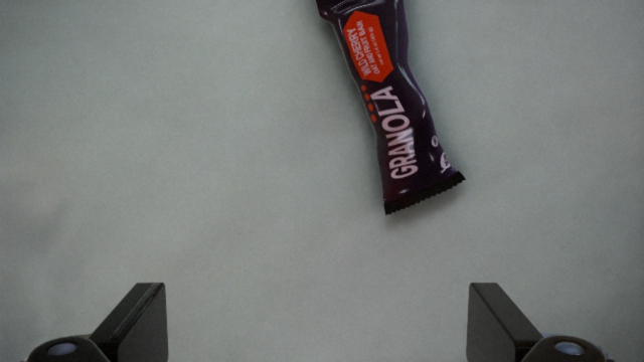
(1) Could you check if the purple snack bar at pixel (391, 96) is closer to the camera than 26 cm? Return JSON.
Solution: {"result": false}
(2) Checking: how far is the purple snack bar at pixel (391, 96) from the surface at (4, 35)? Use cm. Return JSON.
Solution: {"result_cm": 22.3}
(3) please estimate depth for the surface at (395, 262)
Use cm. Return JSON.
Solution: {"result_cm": 39.8}
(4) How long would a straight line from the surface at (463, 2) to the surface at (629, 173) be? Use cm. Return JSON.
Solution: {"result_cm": 14.9}
